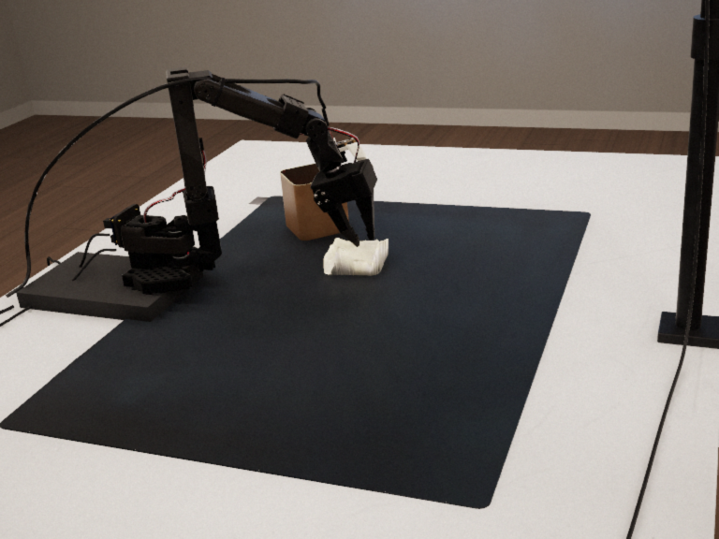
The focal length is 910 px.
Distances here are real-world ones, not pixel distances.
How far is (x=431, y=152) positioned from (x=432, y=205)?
0.256 m

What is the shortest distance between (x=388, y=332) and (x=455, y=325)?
73mm

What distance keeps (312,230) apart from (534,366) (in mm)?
438

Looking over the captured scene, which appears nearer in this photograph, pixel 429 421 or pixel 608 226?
pixel 429 421

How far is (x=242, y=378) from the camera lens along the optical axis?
934mm

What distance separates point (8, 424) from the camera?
89.2 cm

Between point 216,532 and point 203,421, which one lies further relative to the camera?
point 203,421

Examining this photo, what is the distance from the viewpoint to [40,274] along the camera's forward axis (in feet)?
4.014

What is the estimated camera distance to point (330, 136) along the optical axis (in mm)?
1103

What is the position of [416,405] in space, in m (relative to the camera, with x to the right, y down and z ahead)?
(0.053, 0.129, 0.864)

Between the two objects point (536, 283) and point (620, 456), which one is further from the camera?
point (536, 283)

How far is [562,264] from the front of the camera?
43.90 inches

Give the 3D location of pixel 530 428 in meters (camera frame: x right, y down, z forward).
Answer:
(0.153, 0.142, 0.820)

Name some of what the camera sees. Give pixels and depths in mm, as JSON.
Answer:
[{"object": "white crumpled sheet", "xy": [346, 256], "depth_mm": 1125}]

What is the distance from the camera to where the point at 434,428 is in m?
0.828

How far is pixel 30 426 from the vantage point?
886 mm

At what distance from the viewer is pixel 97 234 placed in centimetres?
112.5

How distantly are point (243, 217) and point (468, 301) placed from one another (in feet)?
1.447
